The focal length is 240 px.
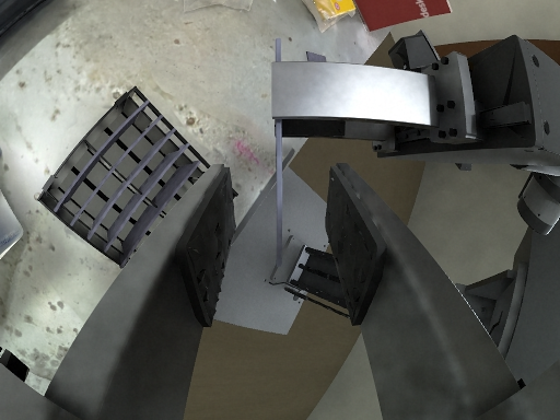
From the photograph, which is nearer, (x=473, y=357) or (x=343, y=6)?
(x=473, y=357)

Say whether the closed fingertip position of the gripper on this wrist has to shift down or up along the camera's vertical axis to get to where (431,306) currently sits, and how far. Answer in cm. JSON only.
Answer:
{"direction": "down", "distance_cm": 1.6}

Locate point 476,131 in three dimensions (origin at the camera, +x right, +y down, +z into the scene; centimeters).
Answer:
(7.8, -3.1, 7.0)

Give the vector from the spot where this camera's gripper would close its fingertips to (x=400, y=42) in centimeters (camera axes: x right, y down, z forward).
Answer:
(7.0, -9.4, 2.3)

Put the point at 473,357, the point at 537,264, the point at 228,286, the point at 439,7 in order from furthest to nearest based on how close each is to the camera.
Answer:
the point at 228,286 > the point at 439,7 > the point at 537,264 > the point at 473,357

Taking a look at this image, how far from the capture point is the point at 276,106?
0.301 ft

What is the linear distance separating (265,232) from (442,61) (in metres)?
0.706

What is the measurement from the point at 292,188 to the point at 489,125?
75.1 centimetres

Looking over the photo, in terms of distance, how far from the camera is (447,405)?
1.6 centimetres

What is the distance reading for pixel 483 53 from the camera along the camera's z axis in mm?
60

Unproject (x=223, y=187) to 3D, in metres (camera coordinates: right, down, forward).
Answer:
(-0.016, -0.006, 0.068)

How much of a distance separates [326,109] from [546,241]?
37.1 cm

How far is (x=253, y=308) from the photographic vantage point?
0.759 metres

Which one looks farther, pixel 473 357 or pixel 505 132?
pixel 505 132

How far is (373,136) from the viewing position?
0.483 ft

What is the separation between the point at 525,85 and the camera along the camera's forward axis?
4.5 cm

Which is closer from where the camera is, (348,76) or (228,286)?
(348,76)

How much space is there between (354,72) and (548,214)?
27.3 centimetres

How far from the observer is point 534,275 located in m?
0.185

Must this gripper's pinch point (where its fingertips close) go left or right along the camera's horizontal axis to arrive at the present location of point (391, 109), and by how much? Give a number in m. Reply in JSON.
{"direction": "right", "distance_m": 0.047}

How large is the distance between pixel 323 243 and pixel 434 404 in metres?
0.961

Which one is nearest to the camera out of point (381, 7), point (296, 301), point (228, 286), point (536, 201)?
point (536, 201)

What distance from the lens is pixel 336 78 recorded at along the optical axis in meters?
0.088

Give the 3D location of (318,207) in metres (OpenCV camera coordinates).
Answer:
(0.148, -0.010, 0.915)

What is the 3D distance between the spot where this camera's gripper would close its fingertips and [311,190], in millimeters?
805

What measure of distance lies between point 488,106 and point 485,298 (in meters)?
0.512

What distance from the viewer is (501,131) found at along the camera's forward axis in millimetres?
62
